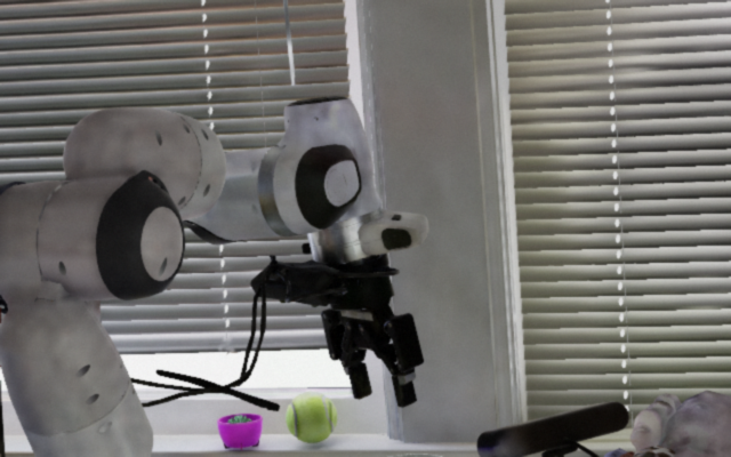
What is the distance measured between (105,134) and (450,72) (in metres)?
0.766

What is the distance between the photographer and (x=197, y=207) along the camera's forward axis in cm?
257.9

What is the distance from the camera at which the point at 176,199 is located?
2542 mm

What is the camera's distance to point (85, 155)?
248.7 cm

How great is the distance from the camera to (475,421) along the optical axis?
3.223 metres

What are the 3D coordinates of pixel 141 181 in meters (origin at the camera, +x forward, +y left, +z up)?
(2.438, 0.207, 0.044)

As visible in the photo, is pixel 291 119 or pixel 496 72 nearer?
pixel 291 119

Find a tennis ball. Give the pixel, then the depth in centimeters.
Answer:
(313, 426), 324.9 centimeters

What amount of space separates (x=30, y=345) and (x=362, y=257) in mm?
559

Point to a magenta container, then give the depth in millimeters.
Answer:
(251, 433), 3263 millimeters

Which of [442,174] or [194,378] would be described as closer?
[194,378]

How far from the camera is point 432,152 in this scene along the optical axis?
3.182m

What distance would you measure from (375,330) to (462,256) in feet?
1.079

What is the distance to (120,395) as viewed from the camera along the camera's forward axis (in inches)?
96.37

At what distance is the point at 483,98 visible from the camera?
317.3 centimetres

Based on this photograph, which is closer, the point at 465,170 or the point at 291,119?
the point at 291,119

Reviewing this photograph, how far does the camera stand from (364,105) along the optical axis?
322.8cm

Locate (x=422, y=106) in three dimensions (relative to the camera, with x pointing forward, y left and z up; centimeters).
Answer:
(317.6, -6.8, 14.6)

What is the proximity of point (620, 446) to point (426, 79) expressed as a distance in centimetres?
49.6
